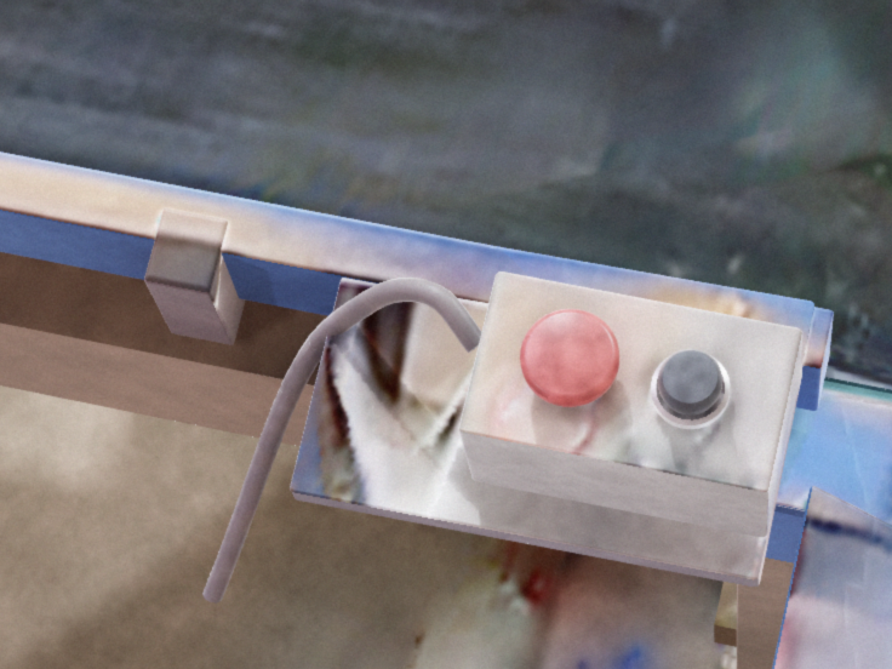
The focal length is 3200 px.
**Question:** For a 0.2 feet opening, is the red stop button located at x=566, y=343 narrow enough? Reply YES or NO.
**Answer:** YES

**Question:** Tell me if the dark grey button located at x=692, y=384 is wider than 0.04 feet. Reply YES or NO.
**Answer:** YES

**Question:** How far back from the lens is the dark grey button located at x=692, y=384? Report lengths in feet.
**Answer:** 4.1 feet

**Question:** Tell me the distance from the viewpoint to the grey cable. Report lengths in feet.
**Answer:** 4.3 feet

